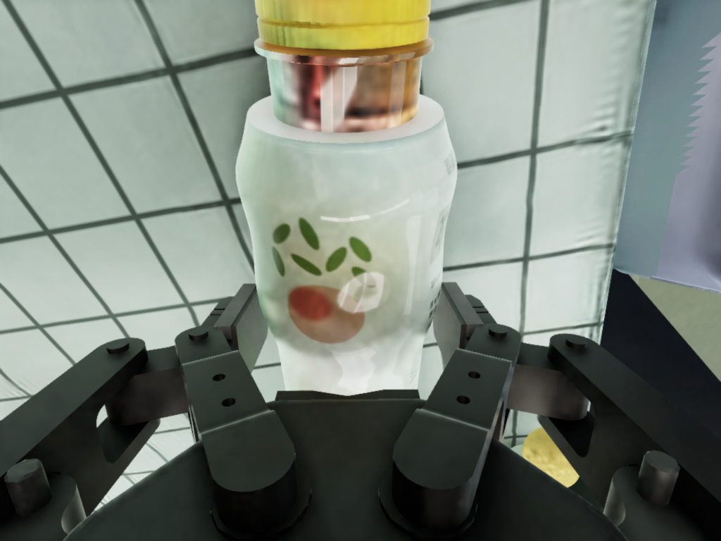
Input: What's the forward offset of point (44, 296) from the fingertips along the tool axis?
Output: 2.7 centimetres
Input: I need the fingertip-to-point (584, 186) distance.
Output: 9.6 centimetres
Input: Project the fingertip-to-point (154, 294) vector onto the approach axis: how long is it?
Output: 2.7 centimetres
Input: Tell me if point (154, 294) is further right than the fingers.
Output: nope
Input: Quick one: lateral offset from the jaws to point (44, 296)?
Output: left by 13.5 centimetres
